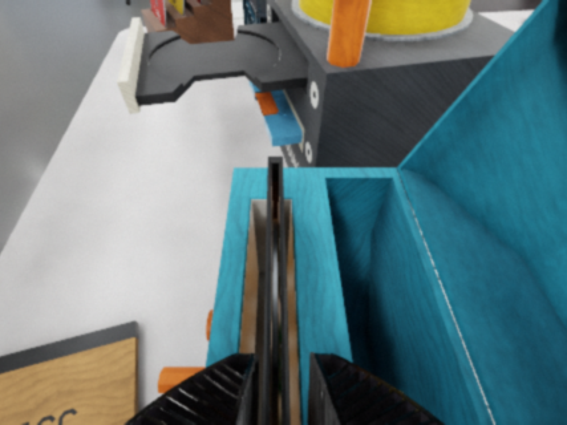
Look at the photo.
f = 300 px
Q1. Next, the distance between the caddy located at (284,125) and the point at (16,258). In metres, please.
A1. 0.298

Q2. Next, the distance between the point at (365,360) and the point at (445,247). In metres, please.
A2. 0.121

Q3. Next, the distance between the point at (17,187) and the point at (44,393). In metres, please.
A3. 1.614

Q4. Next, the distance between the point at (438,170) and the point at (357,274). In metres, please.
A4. 0.100

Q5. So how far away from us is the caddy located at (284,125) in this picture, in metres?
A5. 0.306

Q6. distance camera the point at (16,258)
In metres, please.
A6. 0.295

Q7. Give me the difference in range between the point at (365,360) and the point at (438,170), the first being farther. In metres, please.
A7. 0.037

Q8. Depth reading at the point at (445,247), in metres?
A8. 0.166

